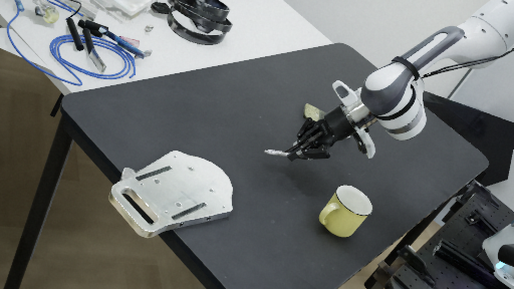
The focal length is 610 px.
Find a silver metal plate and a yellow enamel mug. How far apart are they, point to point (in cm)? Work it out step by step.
Silver metal plate: pixel (186, 179), depth ~ 128.6 cm
Yellow enamel mug: pixel (345, 204), depth ~ 144.2 cm
Offset in the image plane ~ 36.5 cm
Depth offset = 144.2 - 128.6 = 15.6 cm
Distance = sqrt(offset in the image plane**2 + depth offset**2) = sqrt(36.5**2 + 15.6**2) = 39.7 cm
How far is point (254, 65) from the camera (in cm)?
185.2
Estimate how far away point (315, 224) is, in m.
1.396
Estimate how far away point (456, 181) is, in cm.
186.4
